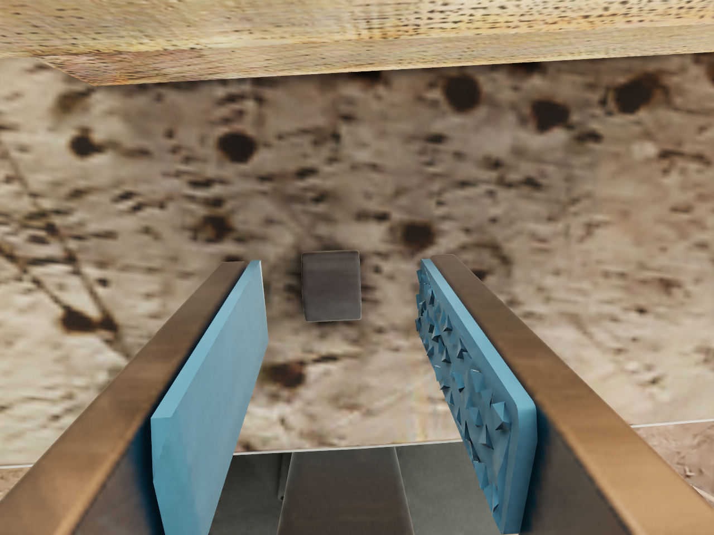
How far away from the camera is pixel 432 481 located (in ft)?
2.168

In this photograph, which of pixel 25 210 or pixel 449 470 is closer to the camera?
pixel 25 210

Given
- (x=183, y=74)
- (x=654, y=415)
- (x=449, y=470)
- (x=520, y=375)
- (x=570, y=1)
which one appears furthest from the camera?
(x=449, y=470)

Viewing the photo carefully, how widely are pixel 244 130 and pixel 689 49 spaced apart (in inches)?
4.85

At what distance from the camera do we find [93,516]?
0.108 feet

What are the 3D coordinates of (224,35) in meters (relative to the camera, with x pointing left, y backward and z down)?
(0.024, -0.075, -0.042)

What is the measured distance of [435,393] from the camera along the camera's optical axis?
0.131m

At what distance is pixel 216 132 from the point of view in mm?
115

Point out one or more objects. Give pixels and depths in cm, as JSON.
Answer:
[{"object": "small dark cylinder", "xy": [328, 292], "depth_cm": 11.3}]

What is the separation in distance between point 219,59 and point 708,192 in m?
0.142

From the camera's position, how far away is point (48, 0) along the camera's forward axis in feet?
0.194

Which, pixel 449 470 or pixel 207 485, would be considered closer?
pixel 207 485

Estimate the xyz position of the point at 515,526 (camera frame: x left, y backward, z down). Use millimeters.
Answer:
(-18, -48, 30)

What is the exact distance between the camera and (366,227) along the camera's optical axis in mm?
121

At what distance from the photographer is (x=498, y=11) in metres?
0.073

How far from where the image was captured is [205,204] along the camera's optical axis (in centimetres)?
11.8

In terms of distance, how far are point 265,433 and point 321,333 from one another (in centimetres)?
3.7

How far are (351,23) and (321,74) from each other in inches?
1.67
